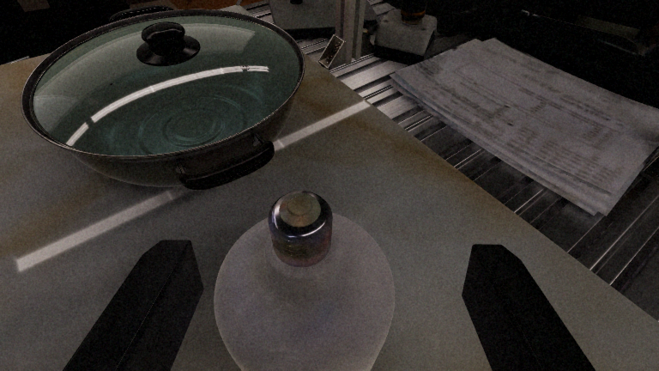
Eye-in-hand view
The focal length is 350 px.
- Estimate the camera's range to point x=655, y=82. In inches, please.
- 18.7 in.
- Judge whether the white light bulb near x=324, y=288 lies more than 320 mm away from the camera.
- No.
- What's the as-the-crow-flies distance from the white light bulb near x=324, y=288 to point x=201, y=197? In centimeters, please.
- 24.5 cm.
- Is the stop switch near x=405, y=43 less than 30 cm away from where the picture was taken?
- No.
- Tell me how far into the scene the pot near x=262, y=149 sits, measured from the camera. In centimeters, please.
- 29.4 cm.
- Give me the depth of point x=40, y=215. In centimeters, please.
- 34.4 cm.
